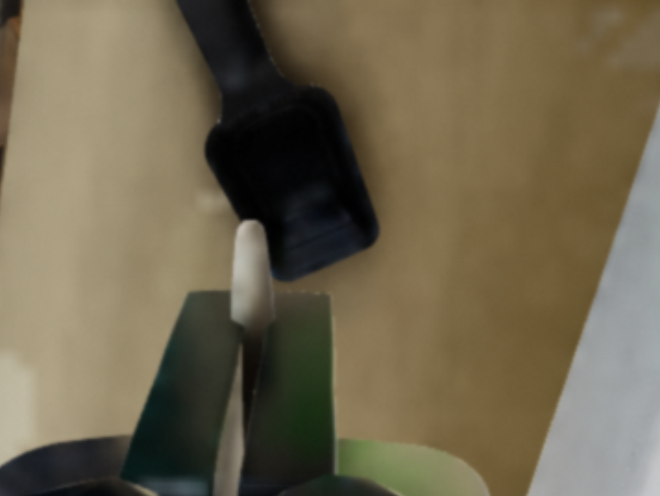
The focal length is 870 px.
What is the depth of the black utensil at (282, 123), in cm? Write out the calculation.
Actual size ≈ 4.5 cm
Endpoints: (205, 151), (338, 104)
Size in the image = sqrt((338 - 205)^2 + (151 - 104)^2) = 141 px
Depth = focal length * actual size / size in the image = 870 * 4.5 / 141 = 27.8 cm
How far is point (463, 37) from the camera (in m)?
0.30
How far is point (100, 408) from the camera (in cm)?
32.8
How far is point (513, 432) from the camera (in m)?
0.35
